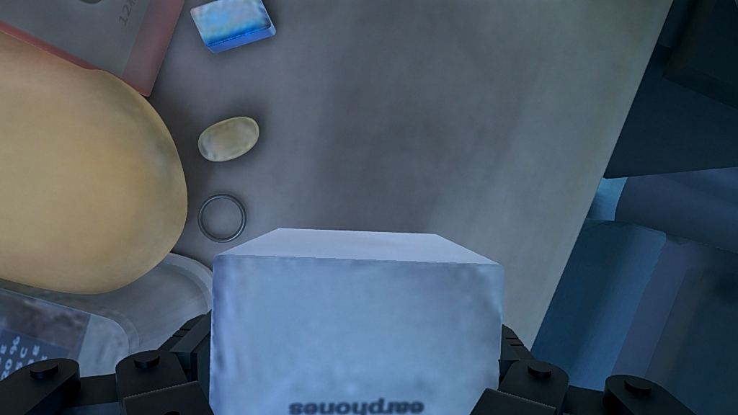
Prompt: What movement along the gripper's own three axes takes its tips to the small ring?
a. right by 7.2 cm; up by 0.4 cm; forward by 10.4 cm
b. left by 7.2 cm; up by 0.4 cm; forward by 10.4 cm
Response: b. left by 7.2 cm; up by 0.4 cm; forward by 10.4 cm

